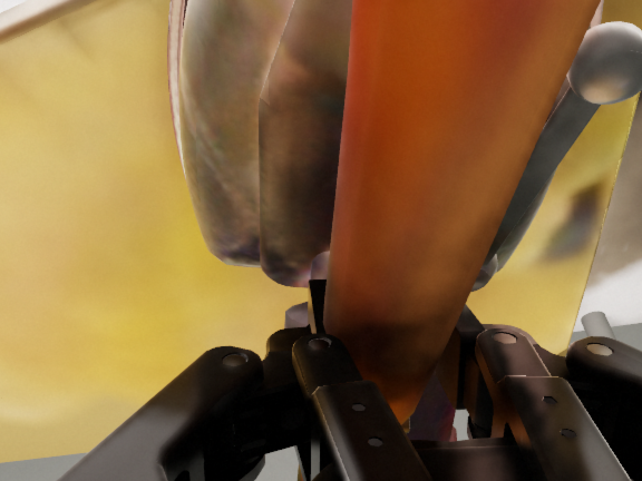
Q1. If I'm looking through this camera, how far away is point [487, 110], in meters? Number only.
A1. 0.072

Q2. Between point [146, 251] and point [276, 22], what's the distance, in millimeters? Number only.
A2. 156

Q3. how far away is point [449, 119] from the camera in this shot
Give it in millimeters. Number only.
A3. 74

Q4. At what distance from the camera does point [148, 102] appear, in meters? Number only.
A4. 0.211

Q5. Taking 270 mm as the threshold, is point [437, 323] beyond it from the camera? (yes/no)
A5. no

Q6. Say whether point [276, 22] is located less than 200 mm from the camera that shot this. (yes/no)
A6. yes

